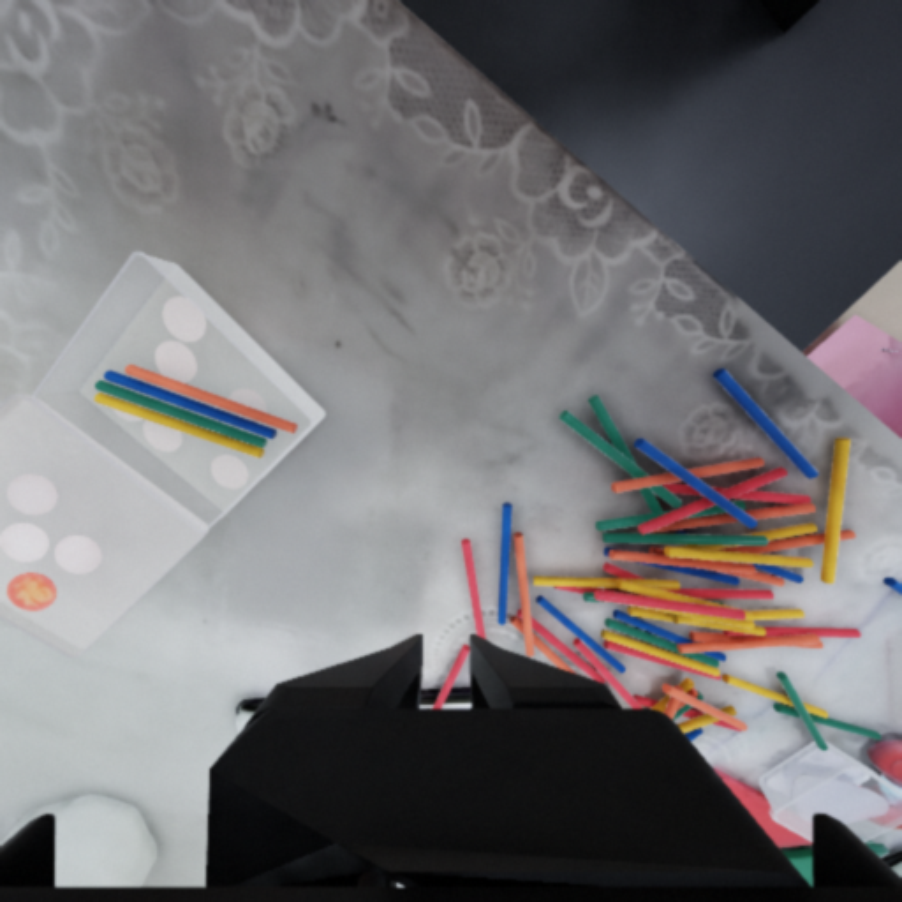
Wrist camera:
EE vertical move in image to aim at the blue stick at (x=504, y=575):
up
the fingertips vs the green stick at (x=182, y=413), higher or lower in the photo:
lower
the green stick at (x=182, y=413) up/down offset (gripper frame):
up 94 mm
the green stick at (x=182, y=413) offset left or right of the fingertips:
left 120 mm
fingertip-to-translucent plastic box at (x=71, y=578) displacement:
left 182 mm, up 15 mm, forward 35 mm
